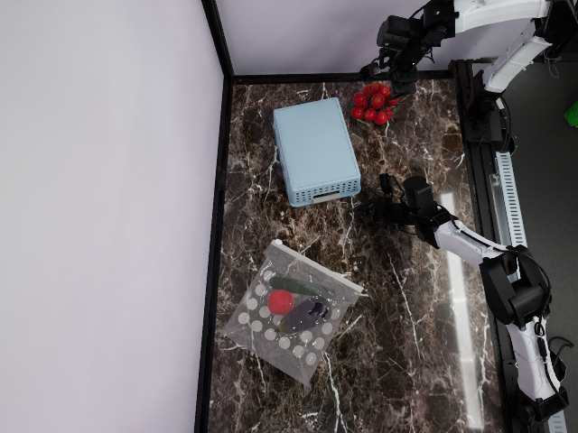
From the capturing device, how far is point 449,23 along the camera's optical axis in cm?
90.5

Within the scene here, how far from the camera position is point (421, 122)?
127.4 centimetres

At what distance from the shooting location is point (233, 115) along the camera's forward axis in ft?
4.33

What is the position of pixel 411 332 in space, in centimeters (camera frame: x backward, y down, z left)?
(-106.5, 29.6, -31.2)

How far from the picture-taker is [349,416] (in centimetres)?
100.6

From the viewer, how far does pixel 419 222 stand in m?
1.01

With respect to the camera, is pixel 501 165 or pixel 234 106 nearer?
pixel 501 165

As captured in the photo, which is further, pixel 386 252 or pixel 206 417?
pixel 386 252

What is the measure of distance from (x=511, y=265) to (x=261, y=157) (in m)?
0.74

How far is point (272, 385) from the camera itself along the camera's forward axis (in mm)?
1038

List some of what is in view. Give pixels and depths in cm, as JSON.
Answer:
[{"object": "translucent zip top bag", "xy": [275, 337], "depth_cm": 100.5}, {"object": "blue plastic basket", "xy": [325, 159], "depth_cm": 115.4}]

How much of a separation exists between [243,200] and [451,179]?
60.3 centimetres

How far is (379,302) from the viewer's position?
109.4 centimetres

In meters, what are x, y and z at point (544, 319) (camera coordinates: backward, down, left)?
(-0.788, 0.195, -0.481)

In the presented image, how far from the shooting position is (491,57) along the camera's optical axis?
1331 mm

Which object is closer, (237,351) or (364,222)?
(237,351)

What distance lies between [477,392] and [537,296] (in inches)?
14.53

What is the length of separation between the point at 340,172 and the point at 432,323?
18.02 inches
